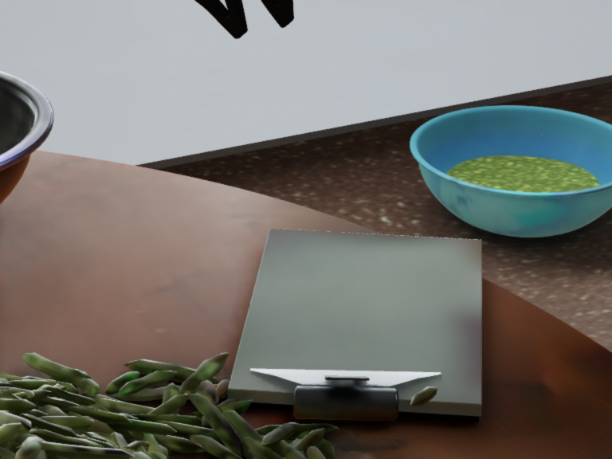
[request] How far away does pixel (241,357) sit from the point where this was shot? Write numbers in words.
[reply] One hundred two centimetres.
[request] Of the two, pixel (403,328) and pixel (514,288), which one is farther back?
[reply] Pixel (514,288).
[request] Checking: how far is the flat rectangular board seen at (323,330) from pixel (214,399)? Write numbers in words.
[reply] Ten centimetres.
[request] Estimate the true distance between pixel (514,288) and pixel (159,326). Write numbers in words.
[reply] One hundred seventy-eight centimetres.
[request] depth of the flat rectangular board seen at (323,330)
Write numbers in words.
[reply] One hundred five centimetres.
